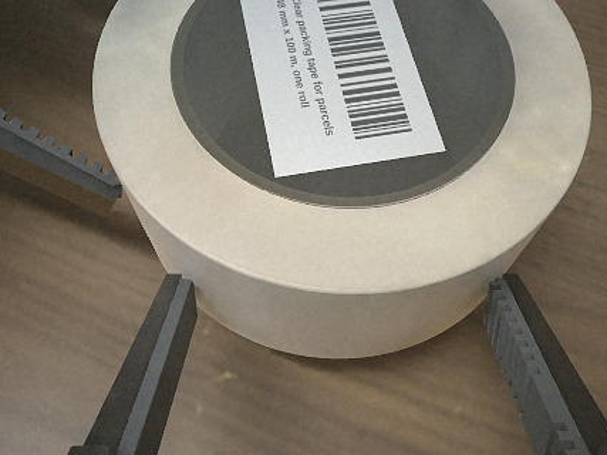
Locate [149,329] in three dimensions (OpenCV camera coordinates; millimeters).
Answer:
(-32, 21, 127)

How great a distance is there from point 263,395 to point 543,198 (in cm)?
9.9

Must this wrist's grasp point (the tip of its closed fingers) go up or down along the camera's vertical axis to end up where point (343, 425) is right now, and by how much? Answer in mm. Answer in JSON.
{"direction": "down", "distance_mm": 40}

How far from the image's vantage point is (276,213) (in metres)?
0.125

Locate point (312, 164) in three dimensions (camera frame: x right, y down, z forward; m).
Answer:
(0.002, -0.013, 0.130)

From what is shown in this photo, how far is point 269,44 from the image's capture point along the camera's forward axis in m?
0.145

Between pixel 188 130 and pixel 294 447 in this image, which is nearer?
pixel 188 130

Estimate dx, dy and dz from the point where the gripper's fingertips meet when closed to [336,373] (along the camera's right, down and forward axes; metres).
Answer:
(0.001, 0.027, 0.036)

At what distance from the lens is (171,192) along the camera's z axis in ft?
0.416

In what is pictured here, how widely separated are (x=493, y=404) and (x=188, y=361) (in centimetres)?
9.2

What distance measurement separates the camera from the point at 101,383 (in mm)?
183

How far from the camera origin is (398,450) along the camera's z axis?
0.563 feet

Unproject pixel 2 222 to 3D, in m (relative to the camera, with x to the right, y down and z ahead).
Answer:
(-0.103, -0.002, 0.211)

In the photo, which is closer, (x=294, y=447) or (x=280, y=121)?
(x=280, y=121)

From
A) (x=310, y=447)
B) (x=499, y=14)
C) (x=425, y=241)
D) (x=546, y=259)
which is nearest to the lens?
(x=425, y=241)

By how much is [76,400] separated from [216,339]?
0.044m

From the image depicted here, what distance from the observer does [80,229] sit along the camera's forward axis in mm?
209

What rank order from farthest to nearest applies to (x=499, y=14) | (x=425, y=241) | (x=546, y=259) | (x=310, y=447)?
(x=546, y=259) > (x=310, y=447) > (x=499, y=14) > (x=425, y=241)

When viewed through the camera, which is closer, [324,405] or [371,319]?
[371,319]

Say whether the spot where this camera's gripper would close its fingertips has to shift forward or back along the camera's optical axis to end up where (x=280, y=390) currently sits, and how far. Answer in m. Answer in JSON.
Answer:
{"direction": "forward", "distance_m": 0.034}

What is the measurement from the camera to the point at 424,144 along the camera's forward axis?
0.433ft

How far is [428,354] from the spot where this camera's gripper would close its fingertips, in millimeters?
52

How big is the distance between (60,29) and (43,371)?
0.481ft

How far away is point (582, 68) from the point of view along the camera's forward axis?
0.469ft

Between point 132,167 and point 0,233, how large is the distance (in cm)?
10.5

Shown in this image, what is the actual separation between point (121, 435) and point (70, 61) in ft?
0.617

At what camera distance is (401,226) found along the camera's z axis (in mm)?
123
